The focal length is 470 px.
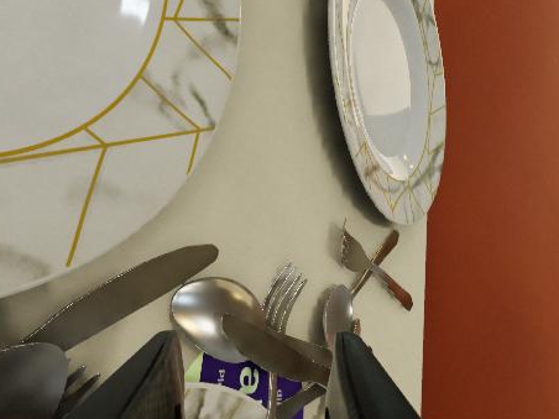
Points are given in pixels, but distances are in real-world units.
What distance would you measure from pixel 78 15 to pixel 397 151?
31.0cm

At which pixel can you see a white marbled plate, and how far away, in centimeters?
(392,15), 42.4 centimeters

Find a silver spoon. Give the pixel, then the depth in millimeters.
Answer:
[334,319], 322 millimeters

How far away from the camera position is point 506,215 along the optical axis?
0.820 meters

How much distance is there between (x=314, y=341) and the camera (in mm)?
305

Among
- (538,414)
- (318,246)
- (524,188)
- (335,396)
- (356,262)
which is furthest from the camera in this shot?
(524,188)

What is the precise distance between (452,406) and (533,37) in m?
0.675

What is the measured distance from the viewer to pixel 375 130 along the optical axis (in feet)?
1.256

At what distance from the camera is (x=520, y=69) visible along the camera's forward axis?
865 mm

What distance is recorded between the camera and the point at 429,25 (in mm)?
470

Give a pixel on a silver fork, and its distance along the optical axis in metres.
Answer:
(354,262), 0.349 metres

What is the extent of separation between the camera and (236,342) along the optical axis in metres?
0.212

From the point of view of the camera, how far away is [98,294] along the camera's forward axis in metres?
0.175

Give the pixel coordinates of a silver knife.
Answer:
[281,365]

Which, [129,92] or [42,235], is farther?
[129,92]

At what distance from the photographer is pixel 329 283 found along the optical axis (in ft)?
1.062

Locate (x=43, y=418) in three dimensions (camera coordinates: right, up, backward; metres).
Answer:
(-0.073, -0.065, -0.148)

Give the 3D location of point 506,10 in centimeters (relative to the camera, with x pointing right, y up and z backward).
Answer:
(43.1, 37.8, -89.9)

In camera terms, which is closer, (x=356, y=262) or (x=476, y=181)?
(x=356, y=262)

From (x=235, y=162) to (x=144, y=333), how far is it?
0.097 m

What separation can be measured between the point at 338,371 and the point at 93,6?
16.2 centimetres
